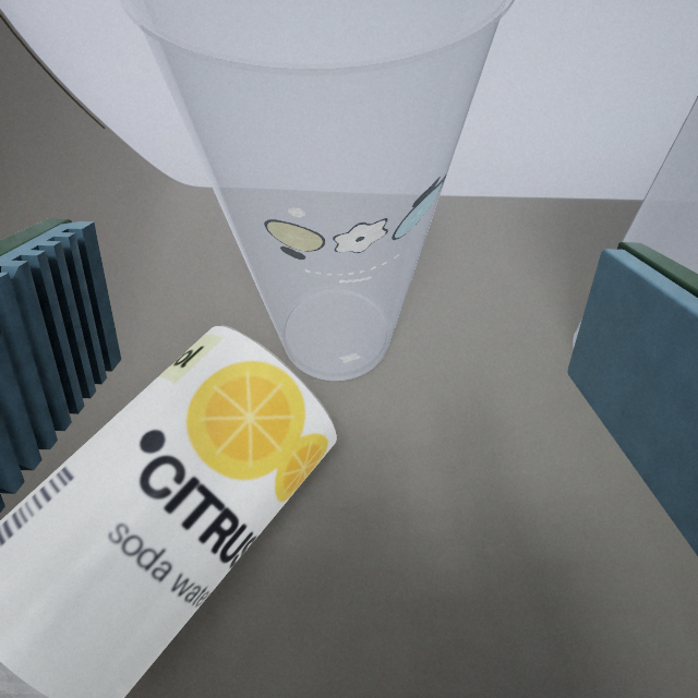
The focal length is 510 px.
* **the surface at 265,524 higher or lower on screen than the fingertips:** lower
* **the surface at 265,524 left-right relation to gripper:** left
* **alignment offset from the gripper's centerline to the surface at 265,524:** left 1.0 inches; down 3.6 inches
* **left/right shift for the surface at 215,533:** left 1.4 inches
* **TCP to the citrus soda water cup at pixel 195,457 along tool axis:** 1.3 inches
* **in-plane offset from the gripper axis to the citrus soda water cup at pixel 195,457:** left 1.7 inches; down 2.4 inches
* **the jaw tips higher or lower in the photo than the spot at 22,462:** higher
